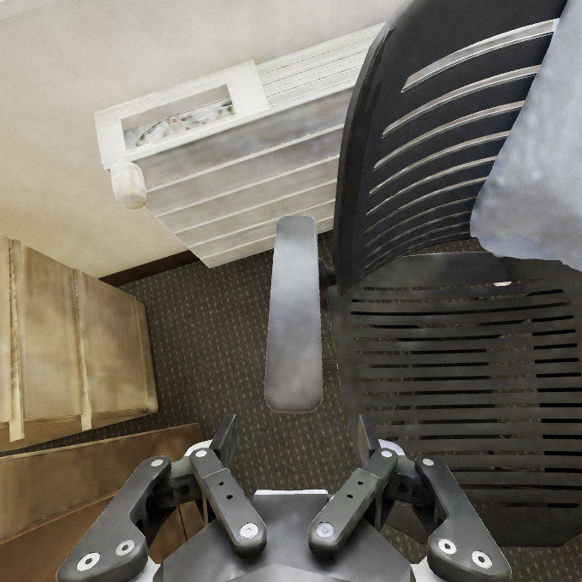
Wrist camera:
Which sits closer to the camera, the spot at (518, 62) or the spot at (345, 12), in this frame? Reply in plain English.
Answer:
That would be the spot at (518, 62).
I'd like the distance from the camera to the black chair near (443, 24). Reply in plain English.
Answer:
The camera is 8.9 in from the black chair near (443, 24).
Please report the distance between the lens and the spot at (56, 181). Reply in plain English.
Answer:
29.9 in or so.
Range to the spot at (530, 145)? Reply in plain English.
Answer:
Maybe 10.7 in.
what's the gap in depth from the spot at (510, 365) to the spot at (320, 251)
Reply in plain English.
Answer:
The gap is 24.5 in.
